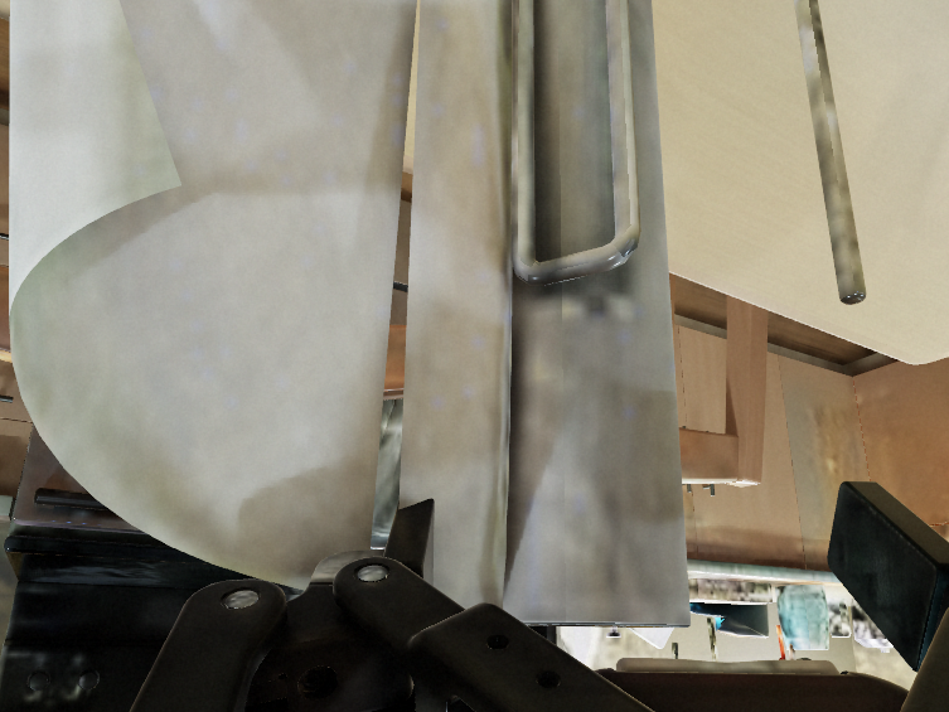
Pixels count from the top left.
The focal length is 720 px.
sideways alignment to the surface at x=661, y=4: 4.2 cm right
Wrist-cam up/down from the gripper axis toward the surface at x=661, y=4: up
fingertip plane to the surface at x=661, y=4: 22.1 cm
